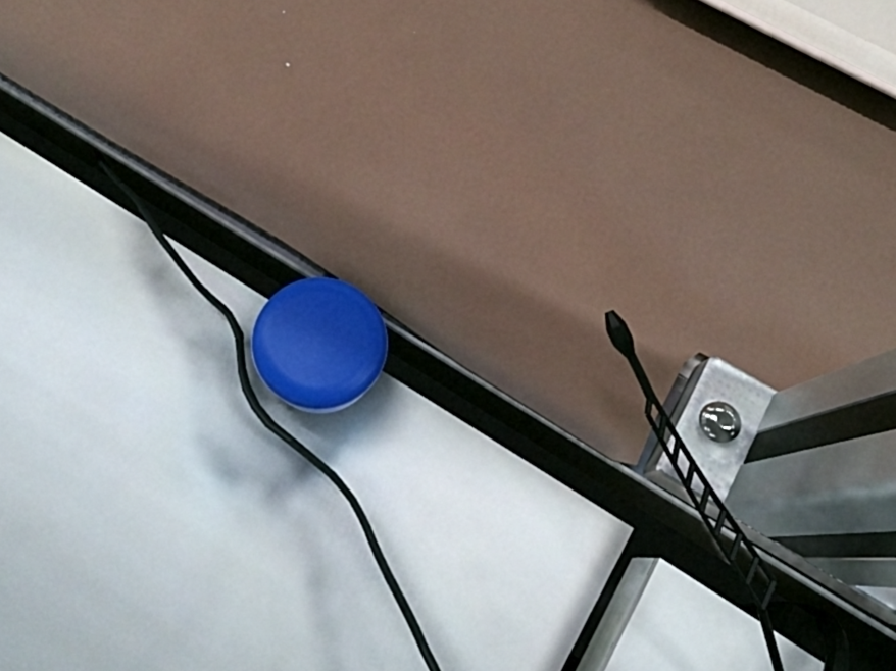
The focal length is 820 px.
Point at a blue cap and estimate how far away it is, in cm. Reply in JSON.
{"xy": [322, 320], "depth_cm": 23.4}
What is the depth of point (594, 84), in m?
0.278
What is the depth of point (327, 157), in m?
0.265
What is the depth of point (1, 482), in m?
0.239
